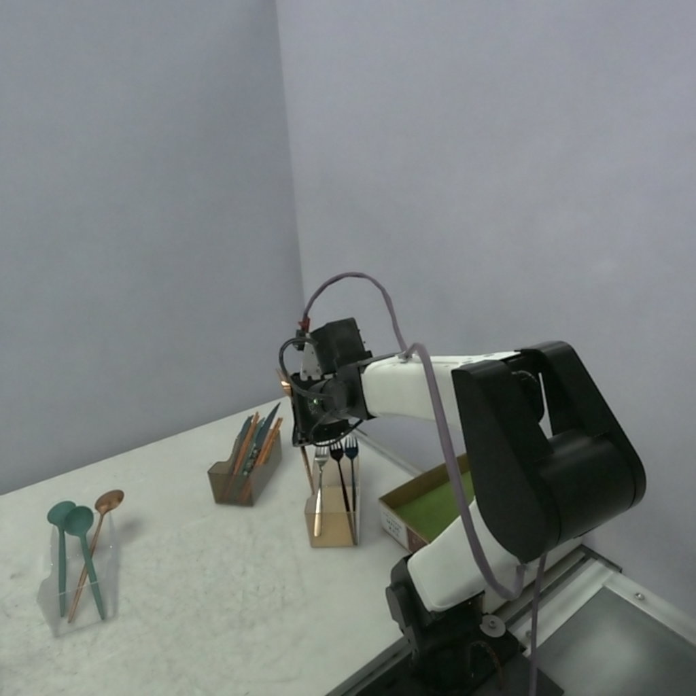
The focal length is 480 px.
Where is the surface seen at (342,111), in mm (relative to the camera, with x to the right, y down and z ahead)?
(-10, -453, 927)

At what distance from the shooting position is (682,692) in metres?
0.517

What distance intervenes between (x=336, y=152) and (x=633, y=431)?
0.726 metres

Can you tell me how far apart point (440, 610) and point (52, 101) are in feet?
3.219

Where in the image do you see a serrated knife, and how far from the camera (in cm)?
[271,416], 99.0 cm

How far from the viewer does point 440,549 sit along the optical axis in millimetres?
443

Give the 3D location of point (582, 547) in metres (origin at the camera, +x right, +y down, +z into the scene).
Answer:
(0.346, 0.295, 0.715)

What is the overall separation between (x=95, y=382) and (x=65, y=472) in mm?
201

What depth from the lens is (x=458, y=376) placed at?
323mm

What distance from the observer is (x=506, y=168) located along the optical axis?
2.208 ft

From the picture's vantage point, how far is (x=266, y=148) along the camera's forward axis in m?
1.080

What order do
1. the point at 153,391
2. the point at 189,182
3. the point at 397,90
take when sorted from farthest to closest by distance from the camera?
the point at 153,391, the point at 189,182, the point at 397,90

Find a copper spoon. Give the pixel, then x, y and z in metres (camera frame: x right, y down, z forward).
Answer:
(111, 499), at (-0.376, 0.240, 0.770)

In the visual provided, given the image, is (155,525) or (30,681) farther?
(155,525)

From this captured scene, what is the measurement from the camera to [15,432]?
94.3cm

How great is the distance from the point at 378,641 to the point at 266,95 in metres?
1.038

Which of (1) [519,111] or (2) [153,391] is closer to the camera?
(1) [519,111]

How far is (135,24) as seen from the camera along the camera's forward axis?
0.881 metres

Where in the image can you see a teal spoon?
[78, 523]

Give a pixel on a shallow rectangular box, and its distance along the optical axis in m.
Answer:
(428, 481), 0.814 m

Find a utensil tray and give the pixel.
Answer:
[236,486]

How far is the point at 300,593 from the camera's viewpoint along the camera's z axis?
2.194ft
